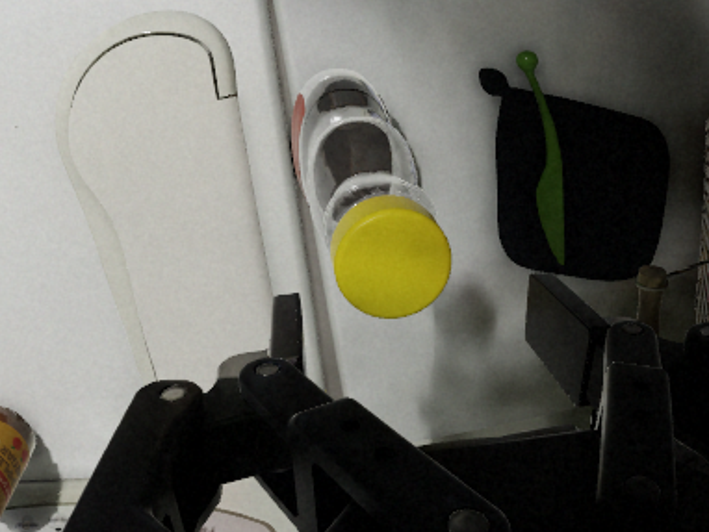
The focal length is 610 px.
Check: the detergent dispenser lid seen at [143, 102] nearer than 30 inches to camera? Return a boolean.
True
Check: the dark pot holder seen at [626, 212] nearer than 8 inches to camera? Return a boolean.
False
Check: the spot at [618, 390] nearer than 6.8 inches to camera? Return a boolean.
True
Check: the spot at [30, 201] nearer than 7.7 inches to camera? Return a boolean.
False
